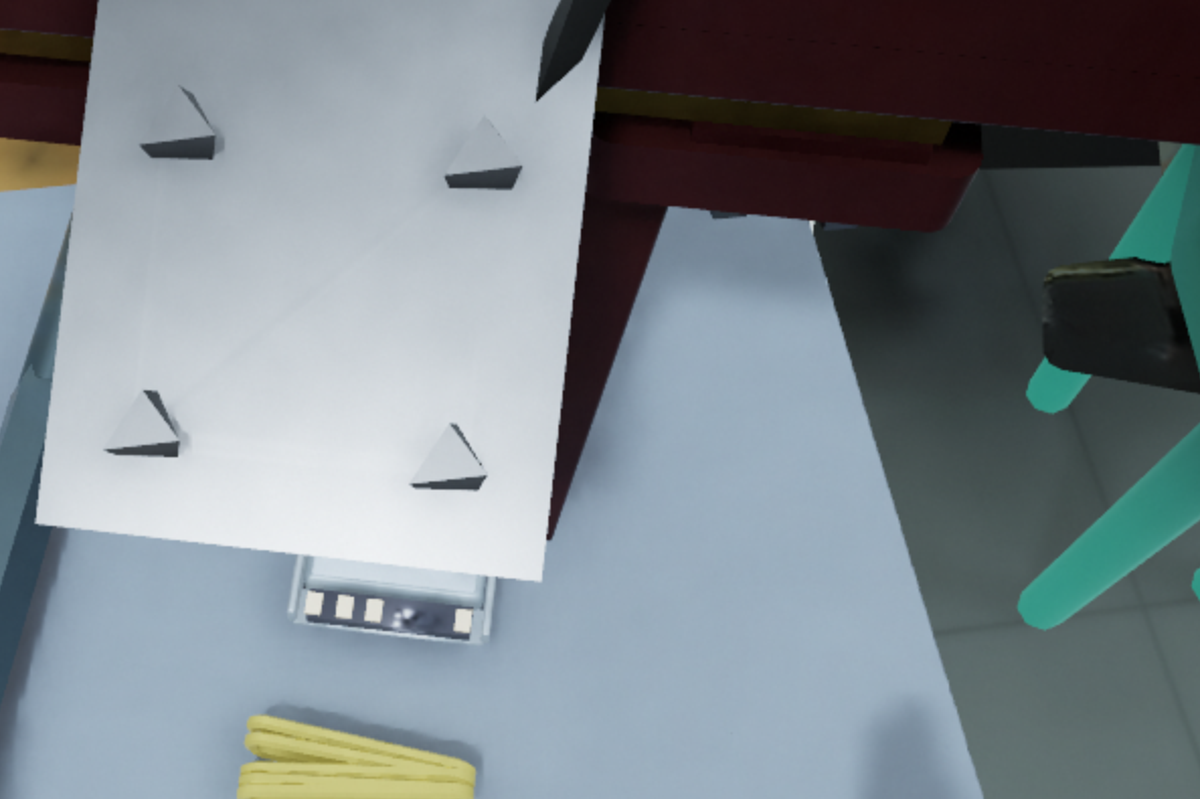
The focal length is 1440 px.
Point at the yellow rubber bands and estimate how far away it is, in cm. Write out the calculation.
Location: (391, 769)
Endpoints: (254, 760), (473, 792)
Apparent size = sqrt((473 - 254)**2 + (792 - 760)**2) = 221 px
Real size ~ 2.4 cm
Depth = focal length * real size / apparent size = 1440 * 2.4 / 221 = 15.6 cm
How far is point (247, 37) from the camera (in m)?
0.08
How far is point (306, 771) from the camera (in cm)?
15.6
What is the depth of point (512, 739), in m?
0.17
